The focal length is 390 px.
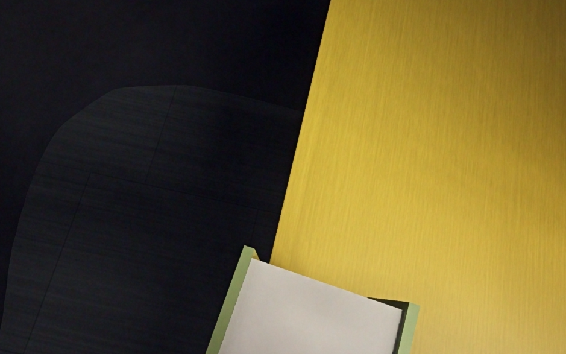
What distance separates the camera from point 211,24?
0.873 metres

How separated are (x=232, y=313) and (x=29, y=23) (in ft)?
2.856

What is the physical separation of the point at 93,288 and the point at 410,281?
95.3 centimetres

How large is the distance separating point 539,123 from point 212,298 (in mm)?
877

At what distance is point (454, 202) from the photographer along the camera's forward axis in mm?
374

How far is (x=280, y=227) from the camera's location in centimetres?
36.0

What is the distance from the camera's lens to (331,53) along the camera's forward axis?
415mm

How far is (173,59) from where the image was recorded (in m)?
1.057

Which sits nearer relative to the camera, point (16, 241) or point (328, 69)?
point (328, 69)

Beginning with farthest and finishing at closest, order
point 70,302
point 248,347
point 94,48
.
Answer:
point 70,302
point 94,48
point 248,347

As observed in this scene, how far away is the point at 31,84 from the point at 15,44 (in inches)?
6.33

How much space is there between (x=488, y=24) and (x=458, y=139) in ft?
0.476

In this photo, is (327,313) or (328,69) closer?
(327,313)

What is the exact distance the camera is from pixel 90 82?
3.575ft

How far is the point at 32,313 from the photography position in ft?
3.348

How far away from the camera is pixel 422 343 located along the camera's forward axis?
1.107ft

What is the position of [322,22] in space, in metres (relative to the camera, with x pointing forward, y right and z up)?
(0.787, 0.078, 0.309)

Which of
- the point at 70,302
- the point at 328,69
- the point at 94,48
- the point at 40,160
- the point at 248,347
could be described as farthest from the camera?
the point at 40,160

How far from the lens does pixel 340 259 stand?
1.163 feet

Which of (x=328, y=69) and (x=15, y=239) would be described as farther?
(x=15, y=239)

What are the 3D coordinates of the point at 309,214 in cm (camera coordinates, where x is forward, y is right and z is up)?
(36.5, 2.5, -3.5)

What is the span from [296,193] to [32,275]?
996 mm

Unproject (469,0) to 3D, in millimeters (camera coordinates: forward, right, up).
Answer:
(442, 208, 197)
